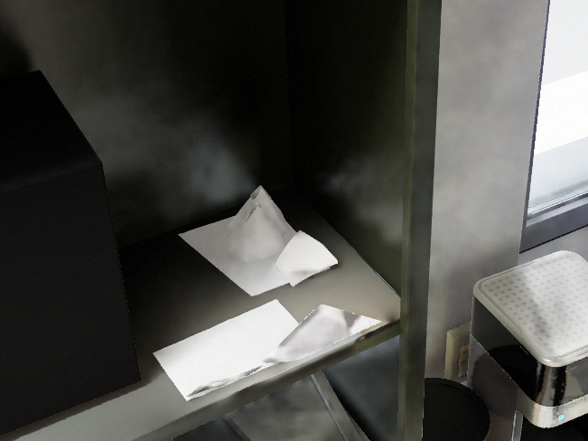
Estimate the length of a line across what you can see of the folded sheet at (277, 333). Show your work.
Physical span ~ 19.3 cm
Endpoints: (171, 379), (336, 308)
Span in pixels = sqrt((336 - 171)**2 + (379 - 308)**2) = 180 px
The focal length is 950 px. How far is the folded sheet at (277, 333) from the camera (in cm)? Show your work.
Distance = focal length * physical span / span in pixels = 950 * 19.3 / 180 = 101.9 cm
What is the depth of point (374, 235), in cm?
110.9
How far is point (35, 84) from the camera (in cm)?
97.1
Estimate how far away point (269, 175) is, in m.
1.257
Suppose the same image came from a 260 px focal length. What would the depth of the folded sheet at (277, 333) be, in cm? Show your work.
Distance = focal length * physical span / span in pixels = 260 * 19.3 / 180 = 27.9 cm
